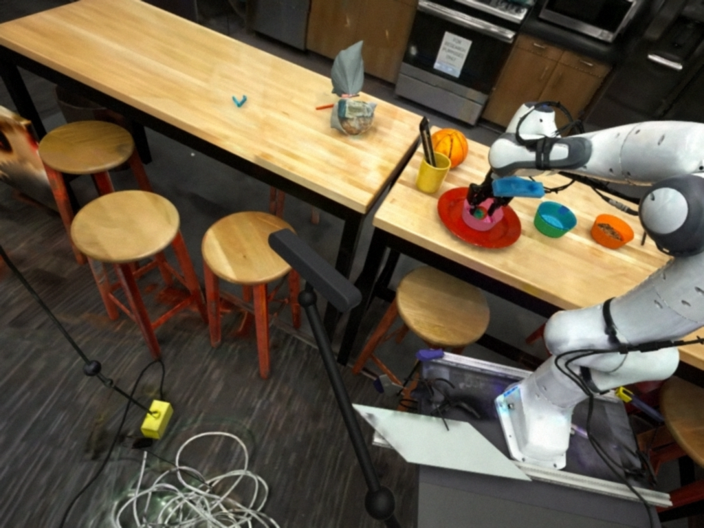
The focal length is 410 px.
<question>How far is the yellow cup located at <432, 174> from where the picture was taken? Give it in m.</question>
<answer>1.25</answer>
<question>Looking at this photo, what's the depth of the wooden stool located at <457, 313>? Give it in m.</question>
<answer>1.42</answer>
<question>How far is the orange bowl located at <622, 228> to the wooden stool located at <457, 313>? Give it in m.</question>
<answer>0.58</answer>
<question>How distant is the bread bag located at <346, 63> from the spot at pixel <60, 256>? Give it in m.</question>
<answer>1.67</answer>
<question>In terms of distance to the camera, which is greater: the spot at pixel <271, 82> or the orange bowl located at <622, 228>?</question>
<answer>spot at pixel <271, 82></answer>
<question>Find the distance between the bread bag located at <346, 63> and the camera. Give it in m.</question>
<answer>1.39</answer>
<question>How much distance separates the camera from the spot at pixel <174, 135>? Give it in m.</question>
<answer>1.42</answer>
